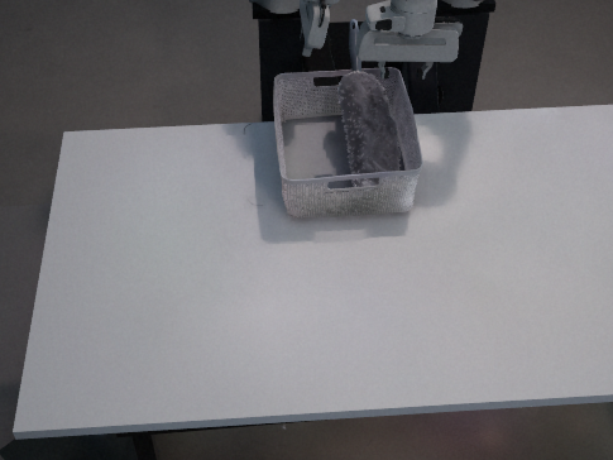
more distant of the surface at (145, 124) / the grey duster at pixel (367, 118): The surface at (145, 124).
distance between the surface at (491, 283) and the grey duster at pixel (367, 118): 0.43 metres.
estimated depth of the surface at (449, 90): 2.62 metres.
